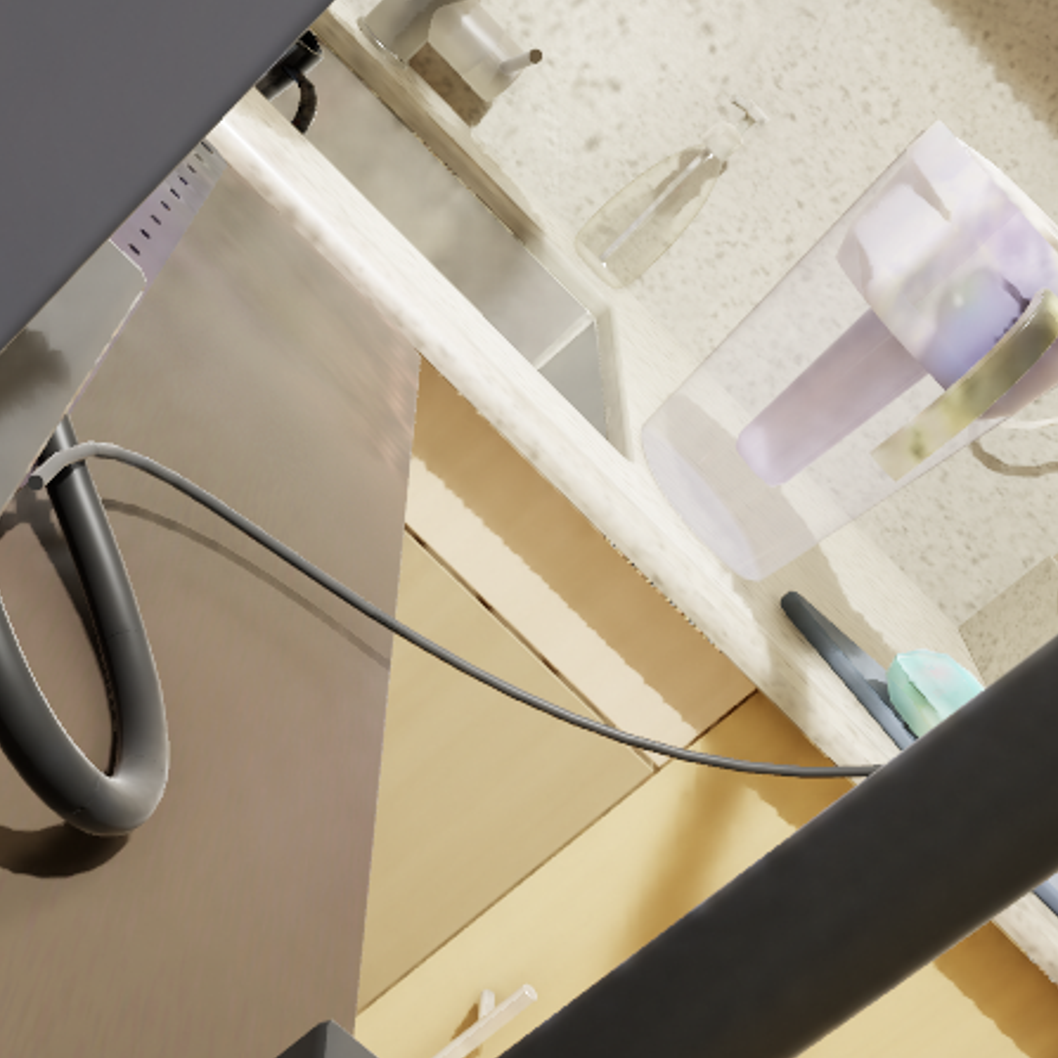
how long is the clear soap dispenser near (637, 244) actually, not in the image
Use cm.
13.1 cm
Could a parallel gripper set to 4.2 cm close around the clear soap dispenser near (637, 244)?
no
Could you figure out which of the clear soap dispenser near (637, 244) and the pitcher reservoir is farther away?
the clear soap dispenser
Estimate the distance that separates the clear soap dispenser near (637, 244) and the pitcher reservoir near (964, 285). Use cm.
51.9 cm
